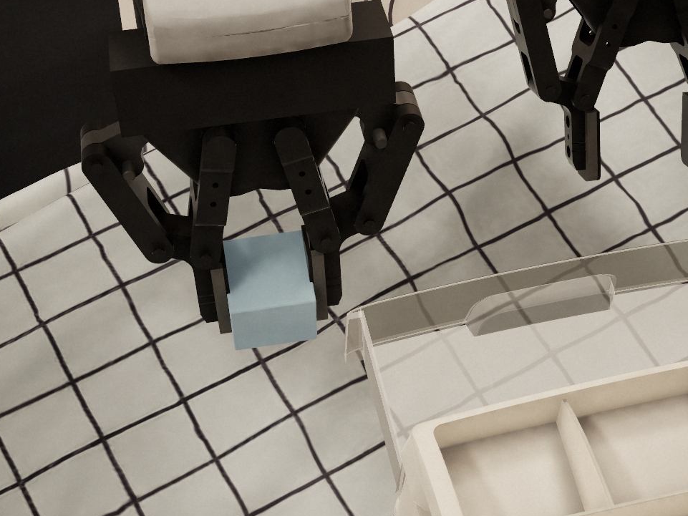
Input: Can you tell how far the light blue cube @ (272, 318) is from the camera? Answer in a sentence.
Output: In this image, the depth of the light blue cube @ (272, 318) is roughly 0.619 m.
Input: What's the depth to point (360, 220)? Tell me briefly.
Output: The distance from the camera to point (360, 220) is 0.599 m.
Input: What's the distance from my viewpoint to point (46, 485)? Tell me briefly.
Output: The scene depth at point (46, 485) is 0.780 m.
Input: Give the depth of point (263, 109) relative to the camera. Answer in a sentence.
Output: The estimated depth of point (263, 109) from the camera is 0.483 m.
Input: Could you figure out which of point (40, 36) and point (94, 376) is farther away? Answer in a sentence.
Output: Depth comparison of point (40, 36) and point (94, 376): the farther is point (40, 36).
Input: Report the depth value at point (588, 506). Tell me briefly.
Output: Point (588, 506) sits 0.582 m from the camera.
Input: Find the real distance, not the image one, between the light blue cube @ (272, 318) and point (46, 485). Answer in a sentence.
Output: Point (46, 485) lies at a distance from the light blue cube @ (272, 318) of about 0.225 m.
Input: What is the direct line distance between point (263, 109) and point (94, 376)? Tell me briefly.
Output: Point (263, 109) and point (94, 376) are 0.364 m apart.
